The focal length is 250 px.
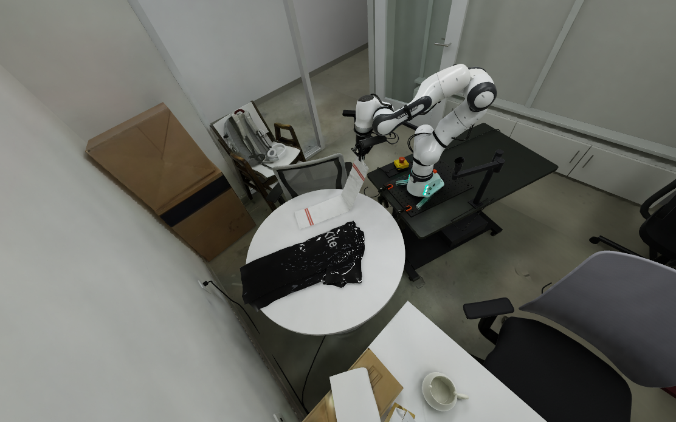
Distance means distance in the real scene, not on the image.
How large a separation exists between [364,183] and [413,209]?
1.290 metres

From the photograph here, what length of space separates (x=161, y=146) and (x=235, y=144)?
0.630 meters

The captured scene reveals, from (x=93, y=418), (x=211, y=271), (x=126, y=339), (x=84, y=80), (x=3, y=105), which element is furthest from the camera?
(x=211, y=271)

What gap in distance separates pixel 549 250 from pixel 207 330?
2.476 m

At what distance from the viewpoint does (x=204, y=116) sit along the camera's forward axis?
2.011 metres

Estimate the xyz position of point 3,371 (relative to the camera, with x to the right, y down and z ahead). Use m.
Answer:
(-0.501, 0.239, 0.379)

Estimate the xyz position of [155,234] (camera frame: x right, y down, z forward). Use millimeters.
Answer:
(-1144, 143, 1567)

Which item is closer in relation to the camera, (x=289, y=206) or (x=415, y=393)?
(x=415, y=393)

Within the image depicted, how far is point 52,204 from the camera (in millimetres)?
790

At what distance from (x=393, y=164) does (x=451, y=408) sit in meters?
1.321

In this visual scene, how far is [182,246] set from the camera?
198.2cm

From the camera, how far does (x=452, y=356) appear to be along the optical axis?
1.063 meters

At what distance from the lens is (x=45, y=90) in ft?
4.524

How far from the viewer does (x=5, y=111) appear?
0.943 meters

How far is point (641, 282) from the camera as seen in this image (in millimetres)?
887

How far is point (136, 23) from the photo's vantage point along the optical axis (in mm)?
1474

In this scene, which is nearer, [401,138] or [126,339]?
[126,339]
